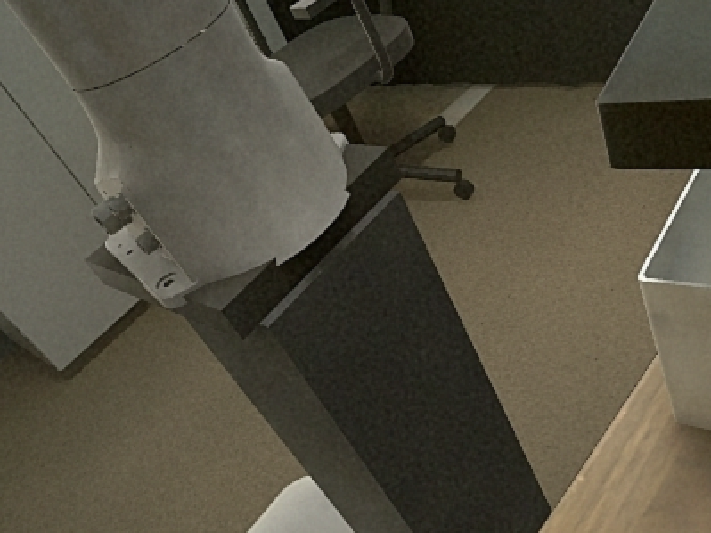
Input: Using depth, how far is the point at (79, 70) from the point at (230, 389)? Report lengths in feet.
Output: 5.2 ft
Input: how far away is the point at (656, 441) from the camera in this shot
Report lengths in feet.
Output: 1.0 ft
Input: The point at (474, 262) or the point at (553, 352), which one's closer?
Output: the point at (553, 352)
